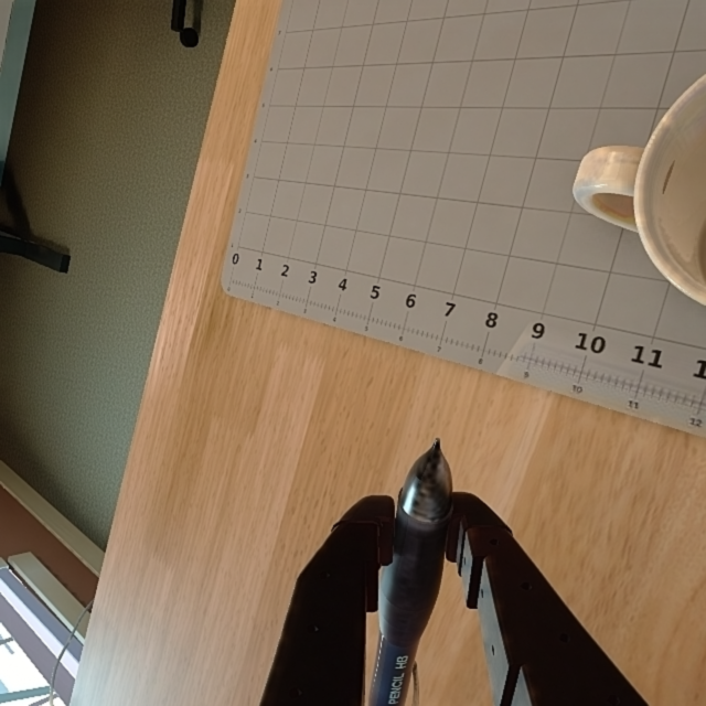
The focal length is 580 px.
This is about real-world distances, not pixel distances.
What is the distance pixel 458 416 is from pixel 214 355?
0.202 m

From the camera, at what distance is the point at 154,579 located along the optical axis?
455mm

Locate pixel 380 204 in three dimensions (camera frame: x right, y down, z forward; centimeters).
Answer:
(1.6, -9.0, 34.9)

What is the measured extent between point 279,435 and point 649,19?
1.003 feet

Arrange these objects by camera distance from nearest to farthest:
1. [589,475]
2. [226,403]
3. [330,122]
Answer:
1. [589,475]
2. [330,122]
3. [226,403]

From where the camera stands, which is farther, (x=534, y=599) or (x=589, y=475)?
(x=589, y=475)

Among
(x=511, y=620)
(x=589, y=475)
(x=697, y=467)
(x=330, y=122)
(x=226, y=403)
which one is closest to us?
(x=511, y=620)

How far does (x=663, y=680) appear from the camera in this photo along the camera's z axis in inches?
9.85

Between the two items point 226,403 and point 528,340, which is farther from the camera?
point 226,403

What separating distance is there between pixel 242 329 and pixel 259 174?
11.1 cm

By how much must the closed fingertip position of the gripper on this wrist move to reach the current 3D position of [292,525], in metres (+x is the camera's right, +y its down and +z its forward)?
(-0.045, 0.082, 0.257)

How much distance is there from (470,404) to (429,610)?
0.193 metres

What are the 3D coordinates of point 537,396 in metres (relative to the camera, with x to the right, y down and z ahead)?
(0.093, 0.022, 0.289)

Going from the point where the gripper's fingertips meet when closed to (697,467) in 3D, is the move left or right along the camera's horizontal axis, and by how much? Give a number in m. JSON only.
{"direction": "right", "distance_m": 0.142}

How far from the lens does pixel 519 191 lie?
299 mm

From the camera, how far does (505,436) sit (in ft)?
0.977

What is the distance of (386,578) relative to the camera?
12.1cm

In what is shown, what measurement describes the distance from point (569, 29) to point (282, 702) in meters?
0.319

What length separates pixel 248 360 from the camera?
410 millimetres

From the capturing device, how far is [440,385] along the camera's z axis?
321mm

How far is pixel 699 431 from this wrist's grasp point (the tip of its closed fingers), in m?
0.190

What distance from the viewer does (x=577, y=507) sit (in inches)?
10.83

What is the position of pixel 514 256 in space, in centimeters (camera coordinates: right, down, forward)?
(8.3, -5.0, 29.8)

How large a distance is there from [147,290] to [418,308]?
1.793 meters

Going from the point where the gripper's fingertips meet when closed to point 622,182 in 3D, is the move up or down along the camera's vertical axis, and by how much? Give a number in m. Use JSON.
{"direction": "up", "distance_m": 0.086}

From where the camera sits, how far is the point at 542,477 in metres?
0.286
